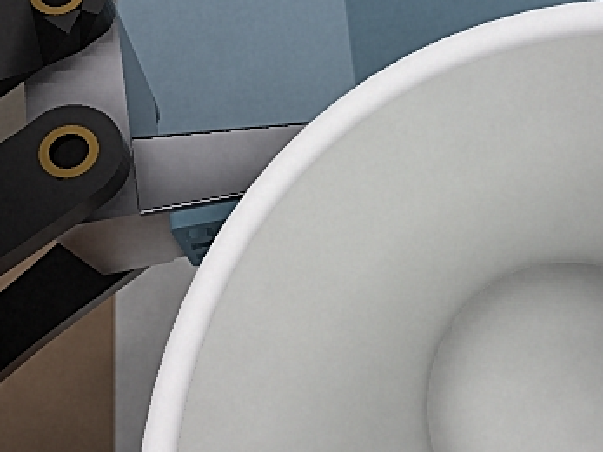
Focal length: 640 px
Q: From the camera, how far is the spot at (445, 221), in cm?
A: about 8.1 centimeters
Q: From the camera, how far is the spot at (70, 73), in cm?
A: about 7.8 centimeters
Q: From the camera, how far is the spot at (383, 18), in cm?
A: about 15.2 centimeters
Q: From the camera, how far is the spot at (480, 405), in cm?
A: about 11.5 centimeters
